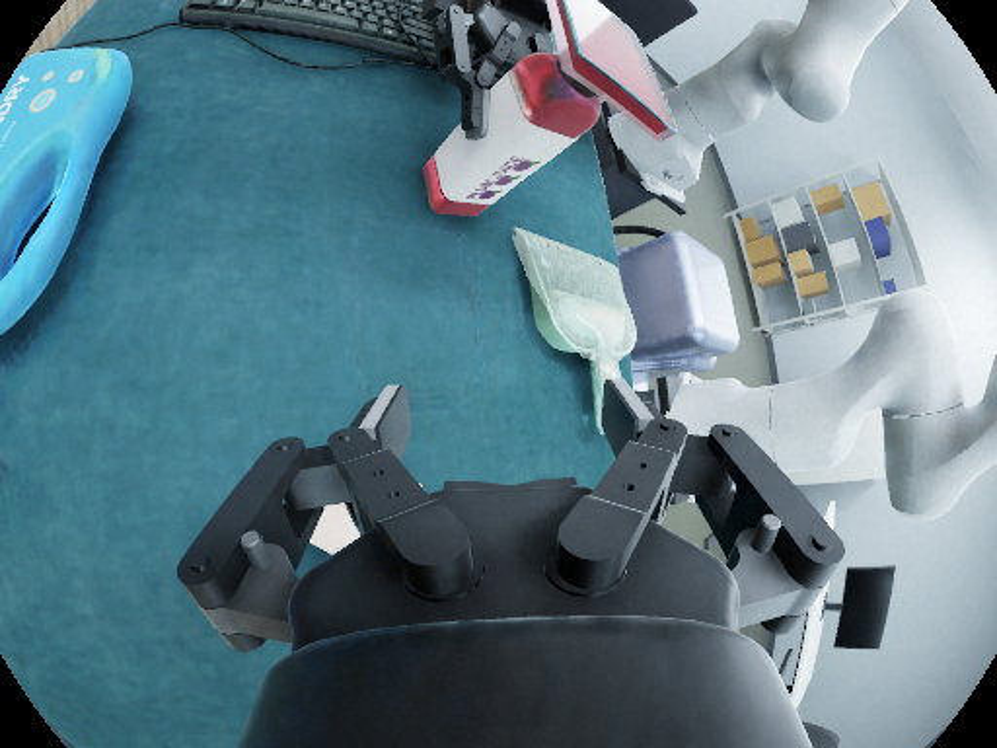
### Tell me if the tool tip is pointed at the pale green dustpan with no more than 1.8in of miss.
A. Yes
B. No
B

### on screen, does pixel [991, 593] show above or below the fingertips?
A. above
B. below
B

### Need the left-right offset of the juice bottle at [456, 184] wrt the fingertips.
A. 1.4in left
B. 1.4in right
A

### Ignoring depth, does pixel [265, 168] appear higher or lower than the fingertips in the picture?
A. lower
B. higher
B

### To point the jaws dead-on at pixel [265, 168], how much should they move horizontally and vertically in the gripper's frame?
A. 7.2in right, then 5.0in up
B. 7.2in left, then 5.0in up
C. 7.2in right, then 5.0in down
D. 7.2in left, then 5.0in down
B

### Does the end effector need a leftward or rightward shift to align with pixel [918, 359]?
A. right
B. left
A

